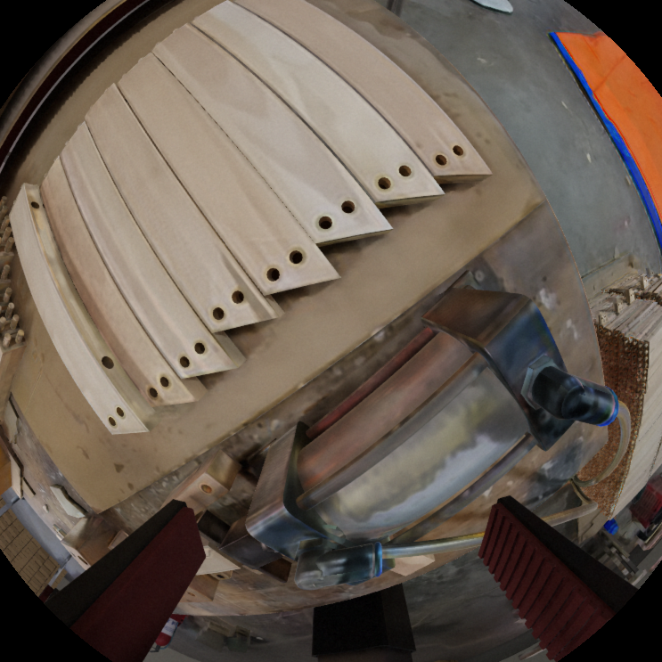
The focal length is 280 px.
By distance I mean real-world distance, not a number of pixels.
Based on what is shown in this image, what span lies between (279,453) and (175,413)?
10.5 centimetres

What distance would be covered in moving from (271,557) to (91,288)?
10.25 inches

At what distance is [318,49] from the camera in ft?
0.42

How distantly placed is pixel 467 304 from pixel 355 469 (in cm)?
10.4

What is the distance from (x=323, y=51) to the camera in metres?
0.13

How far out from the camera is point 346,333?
0.19m

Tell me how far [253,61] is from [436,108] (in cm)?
14.1

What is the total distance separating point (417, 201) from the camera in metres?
0.17

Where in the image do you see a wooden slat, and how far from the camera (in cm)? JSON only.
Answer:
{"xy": [222, 165], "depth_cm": 14.9}

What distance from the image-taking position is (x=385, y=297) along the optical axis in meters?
0.19

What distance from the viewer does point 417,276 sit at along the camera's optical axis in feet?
0.60

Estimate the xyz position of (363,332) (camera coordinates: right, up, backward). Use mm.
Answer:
(23, -1, -191)

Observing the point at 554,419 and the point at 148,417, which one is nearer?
the point at 554,419

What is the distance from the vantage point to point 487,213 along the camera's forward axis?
0.17 metres

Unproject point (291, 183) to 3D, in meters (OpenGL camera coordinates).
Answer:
(-0.024, 0.091, -0.152)

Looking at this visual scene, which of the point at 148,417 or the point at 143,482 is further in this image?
the point at 143,482

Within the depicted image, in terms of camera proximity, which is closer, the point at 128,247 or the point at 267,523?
the point at 267,523

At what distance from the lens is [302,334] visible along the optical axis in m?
0.19
